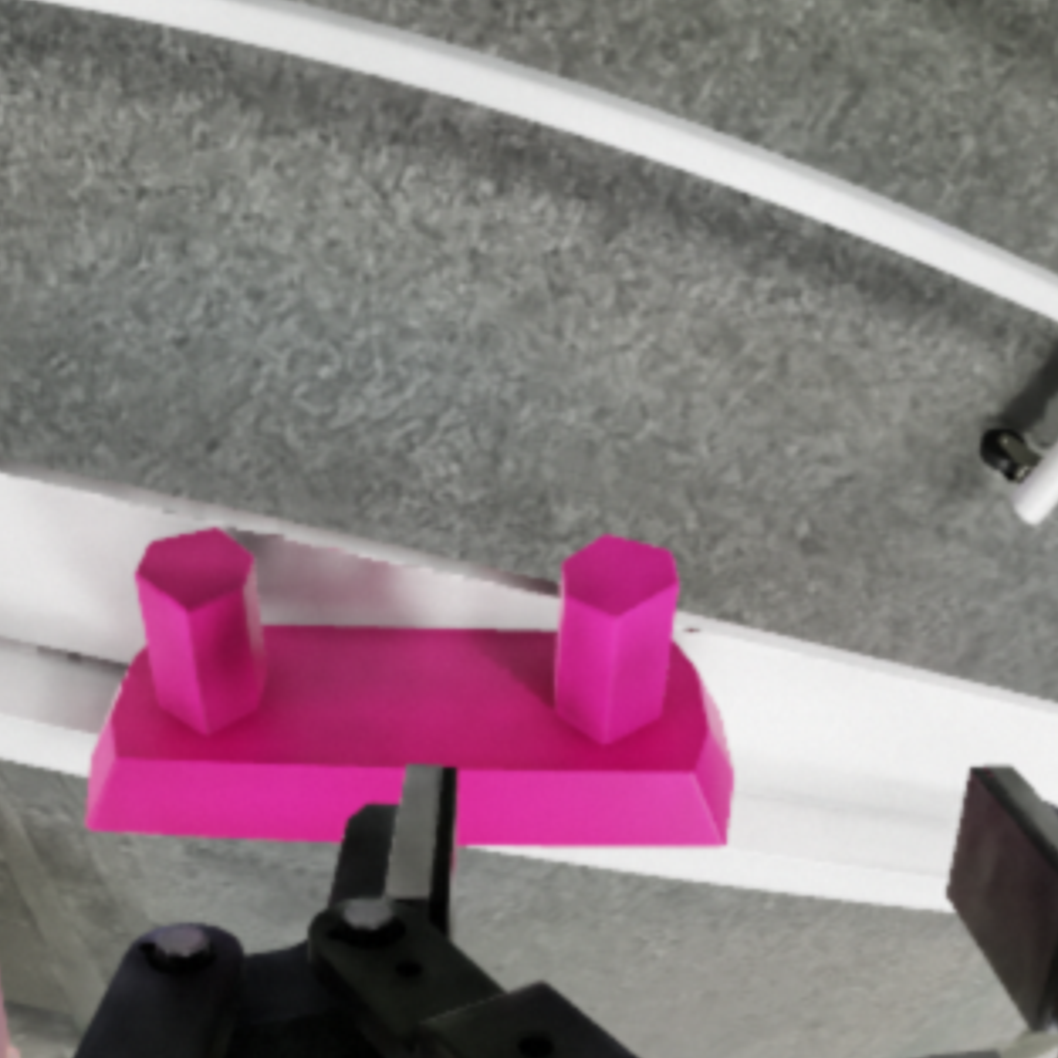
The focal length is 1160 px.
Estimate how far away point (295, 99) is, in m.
0.831
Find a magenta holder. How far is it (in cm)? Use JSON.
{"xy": [556, 701], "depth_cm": 26.4}
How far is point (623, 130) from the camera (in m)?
0.643
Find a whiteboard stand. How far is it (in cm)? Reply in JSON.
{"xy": [887, 755], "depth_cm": 34.0}
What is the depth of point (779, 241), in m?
0.939
